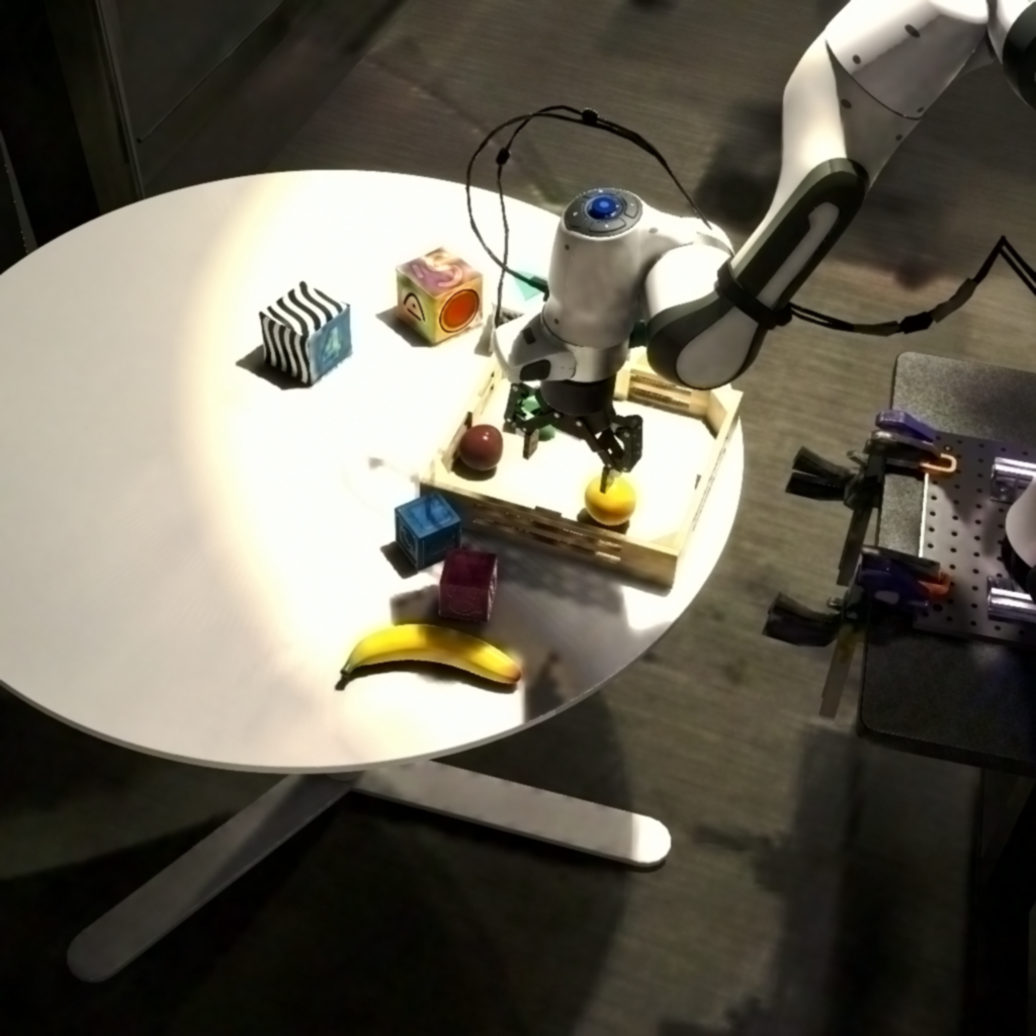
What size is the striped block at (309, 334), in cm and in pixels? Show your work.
Real size ≈ 12.4 cm
Edge pixels: (263, 309), (349, 356)
Apparent size = √((349 − 263)² + (356 − 309)²) = 98 px
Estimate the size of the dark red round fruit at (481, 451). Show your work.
Real size ≈ 5.3 cm
Edge pixels: (481, 424), (481, 470)
Apparent size = 470 − 424 = 46 px
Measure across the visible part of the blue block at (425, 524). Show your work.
Real size ≈ 7.5 cm
Edge pixels: (414, 498), (441, 561)
Apparent size = √((441 − 414)² + (561 − 498)²) = 69 px
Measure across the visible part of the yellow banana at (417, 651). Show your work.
Real size ≈ 15.6 cm
Edge pixels: (353, 649), (505, 655)
Apparent size = √((505 − 353)² + (655 − 649)²) = 152 px
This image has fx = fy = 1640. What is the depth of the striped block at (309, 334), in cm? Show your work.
Distance from the camera = focal length × real size / apparent size = 1640 × 12.4 / 98 = 207.5 cm
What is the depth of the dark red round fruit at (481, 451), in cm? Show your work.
Distance from the camera = focal length × real size / apparent size = 1640 × 5.3 / 46 = 189.0 cm
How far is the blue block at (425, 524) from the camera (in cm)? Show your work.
Distance from the camera = focal length × real size / apparent size = 1640 × 7.5 / 69 = 178.3 cm
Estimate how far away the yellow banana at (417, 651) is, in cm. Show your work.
Distance from the camera = focal length × real size / apparent size = 1640 × 15.6 / 152 = 168.3 cm
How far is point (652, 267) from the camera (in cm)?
149.7
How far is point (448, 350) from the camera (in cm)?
204.0
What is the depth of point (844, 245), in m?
3.423
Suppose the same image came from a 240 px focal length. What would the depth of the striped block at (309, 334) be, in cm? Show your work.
Distance from the camera = focal length × real size / apparent size = 240 × 12.4 / 98 = 30.4 cm
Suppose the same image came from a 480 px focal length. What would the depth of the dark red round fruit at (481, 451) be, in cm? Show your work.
Distance from the camera = focal length × real size / apparent size = 480 × 5.3 / 46 = 55.3 cm
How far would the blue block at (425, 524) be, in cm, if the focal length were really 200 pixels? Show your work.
Distance from the camera = focal length × real size / apparent size = 200 × 7.5 / 69 = 21.7 cm
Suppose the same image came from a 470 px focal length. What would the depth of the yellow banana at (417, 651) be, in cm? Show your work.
Distance from the camera = focal length × real size / apparent size = 470 × 15.6 / 152 = 48.2 cm
